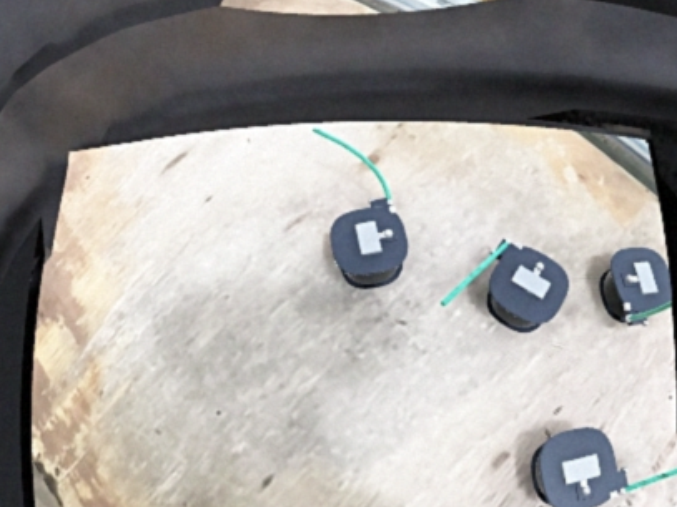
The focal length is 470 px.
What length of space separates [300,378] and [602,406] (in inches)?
5.72

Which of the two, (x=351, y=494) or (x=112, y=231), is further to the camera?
(x=112, y=231)

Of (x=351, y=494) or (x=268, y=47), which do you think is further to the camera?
(x=351, y=494)

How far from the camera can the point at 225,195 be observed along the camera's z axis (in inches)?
10.58

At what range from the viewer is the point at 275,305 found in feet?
0.76

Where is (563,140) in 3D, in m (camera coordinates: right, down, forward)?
(0.135, -0.074, 0.265)

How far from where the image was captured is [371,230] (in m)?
0.22

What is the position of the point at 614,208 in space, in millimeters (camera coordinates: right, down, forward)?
(156, -31, 240)

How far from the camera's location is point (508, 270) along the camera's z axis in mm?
205

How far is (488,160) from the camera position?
26.2 centimetres

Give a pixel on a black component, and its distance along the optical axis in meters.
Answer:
(381, 253), 0.215 meters

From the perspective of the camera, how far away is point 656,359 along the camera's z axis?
7.75 inches

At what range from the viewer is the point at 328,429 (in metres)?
0.20

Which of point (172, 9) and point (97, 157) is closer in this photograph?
point (172, 9)

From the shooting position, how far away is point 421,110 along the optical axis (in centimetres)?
1.8

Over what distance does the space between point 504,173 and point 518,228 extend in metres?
0.04

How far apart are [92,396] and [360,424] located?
143mm
